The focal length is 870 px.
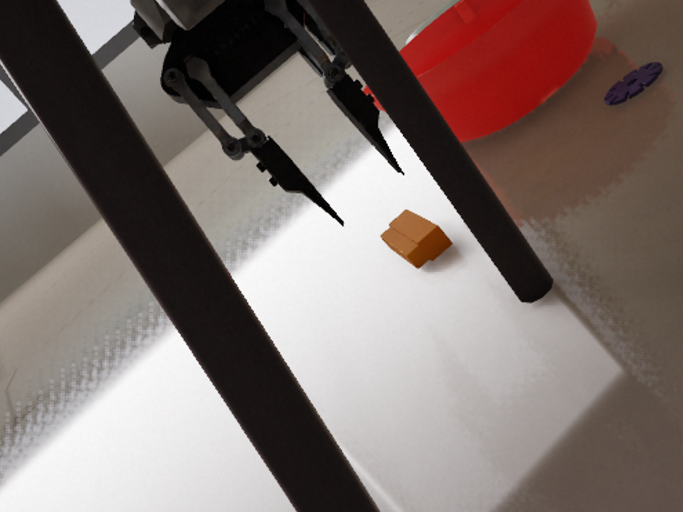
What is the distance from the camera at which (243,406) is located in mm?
186

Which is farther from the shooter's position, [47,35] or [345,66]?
[345,66]

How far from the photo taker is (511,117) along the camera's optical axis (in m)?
0.534

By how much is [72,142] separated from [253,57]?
0.290 metres

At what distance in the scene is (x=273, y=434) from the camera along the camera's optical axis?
187 millimetres

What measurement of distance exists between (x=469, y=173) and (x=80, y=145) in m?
0.168

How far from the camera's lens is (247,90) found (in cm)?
46.7

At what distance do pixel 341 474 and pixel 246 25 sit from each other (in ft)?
1.019

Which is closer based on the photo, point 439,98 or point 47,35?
point 47,35

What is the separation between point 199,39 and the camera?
0.450m

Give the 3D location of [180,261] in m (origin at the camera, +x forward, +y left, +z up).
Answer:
(0.178, 0.033, -0.001)

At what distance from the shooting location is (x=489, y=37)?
0.496m

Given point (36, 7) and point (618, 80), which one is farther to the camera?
point (618, 80)

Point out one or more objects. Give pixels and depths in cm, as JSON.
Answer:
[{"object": "red bowl", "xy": [486, 73], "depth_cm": 51.2}, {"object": "purple notched disc", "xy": [636, 87], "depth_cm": 43.4}, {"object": "orange narrow block", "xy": [409, 239], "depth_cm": 45.8}]

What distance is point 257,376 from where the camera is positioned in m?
0.185

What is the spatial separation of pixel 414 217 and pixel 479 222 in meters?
0.161

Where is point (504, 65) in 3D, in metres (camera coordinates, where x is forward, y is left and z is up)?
(0.508, -0.096, 0.112)

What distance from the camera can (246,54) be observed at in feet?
1.477
